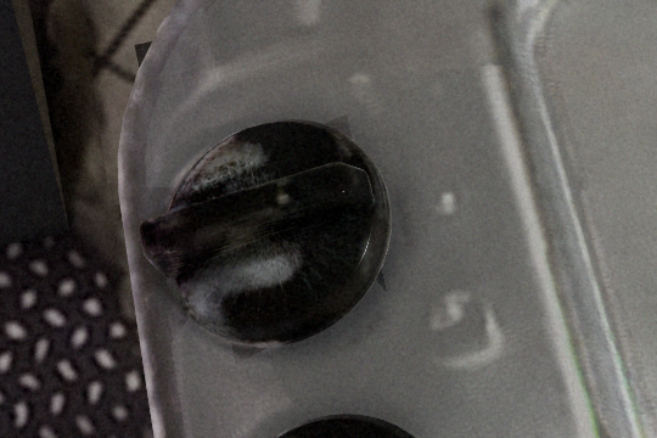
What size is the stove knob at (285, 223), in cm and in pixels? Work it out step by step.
Actual size ≈ 4.6 cm
Endpoints: (191, 318), (362, 147)
Size in the image = √((362 - 191)² + (318 - 147)²) = 242 px
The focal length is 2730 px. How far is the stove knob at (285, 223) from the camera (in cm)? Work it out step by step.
Depth = focal length × actual size / size in the image = 2730 × 4.6 / 242 = 51.9 cm
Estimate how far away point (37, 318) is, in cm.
148.3
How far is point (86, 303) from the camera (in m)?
1.485
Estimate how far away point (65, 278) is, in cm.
149.3
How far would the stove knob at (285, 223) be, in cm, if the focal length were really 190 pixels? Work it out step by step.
Depth = focal length × actual size / size in the image = 190 × 4.6 / 242 = 3.6 cm
